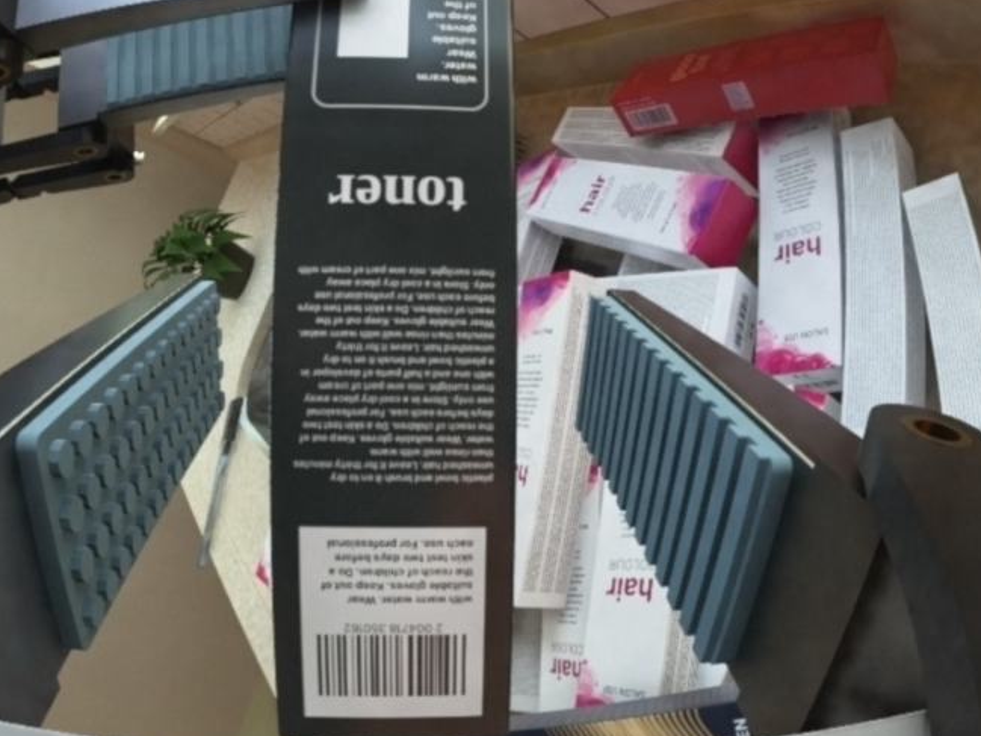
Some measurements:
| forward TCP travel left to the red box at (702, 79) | 10.0 in |
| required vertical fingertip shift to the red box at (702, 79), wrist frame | 2.8 in up |
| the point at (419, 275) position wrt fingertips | 0.1 in to the right; 0.4 in up; 0.2 in forward |
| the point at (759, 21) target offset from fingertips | 8.0 in to the right; 4.5 in up; 11.3 in forward |
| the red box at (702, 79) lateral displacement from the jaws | 6.0 in to the right |
